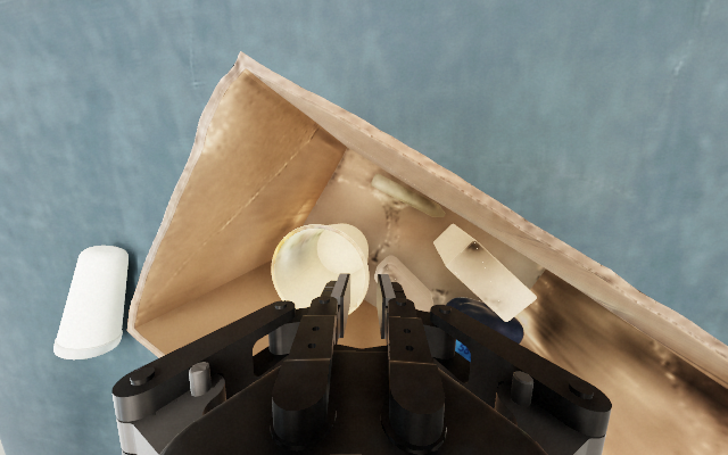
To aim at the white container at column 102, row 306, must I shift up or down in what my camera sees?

Down.

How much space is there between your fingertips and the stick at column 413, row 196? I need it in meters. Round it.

Approx. 0.11 m.

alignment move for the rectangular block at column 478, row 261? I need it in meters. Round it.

Right 0.07 m / up 0.02 m.

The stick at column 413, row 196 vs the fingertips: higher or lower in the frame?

Higher.

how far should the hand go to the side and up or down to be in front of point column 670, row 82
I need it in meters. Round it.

Right 0.24 m / up 0.14 m.

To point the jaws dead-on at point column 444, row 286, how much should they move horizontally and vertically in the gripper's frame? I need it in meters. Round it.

Right 0.08 m / down 0.03 m.

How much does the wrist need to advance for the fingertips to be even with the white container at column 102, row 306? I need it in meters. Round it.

Approx. 0.11 m.

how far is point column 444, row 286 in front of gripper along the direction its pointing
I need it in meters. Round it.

Approx. 0.09 m.

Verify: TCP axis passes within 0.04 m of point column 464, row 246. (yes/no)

No.

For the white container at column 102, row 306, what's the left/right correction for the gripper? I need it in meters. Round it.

Left 0.29 m.

